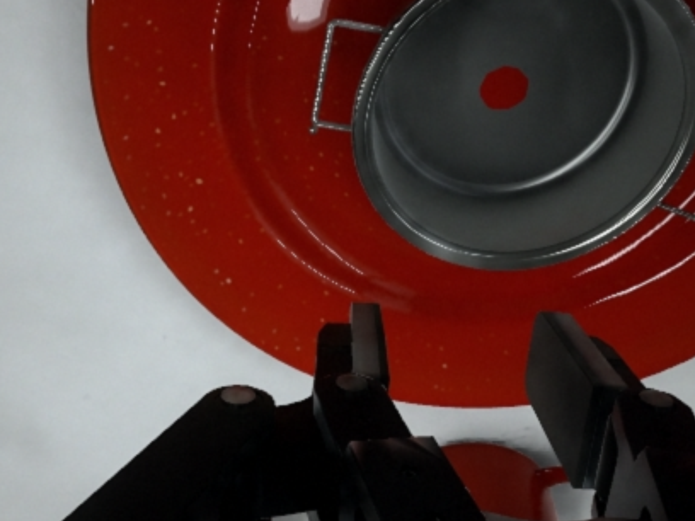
Is it the case that pixel 368,506 is closer to the camera than the small steel pot @ 545,152? (yes/no)
=> yes
does pixel 70,4 sit further than 0.4 meters away from the lens
(yes/no)
=> no
Let me know the depth of pixel 571,150.
=> Maybe 0.255 meters.
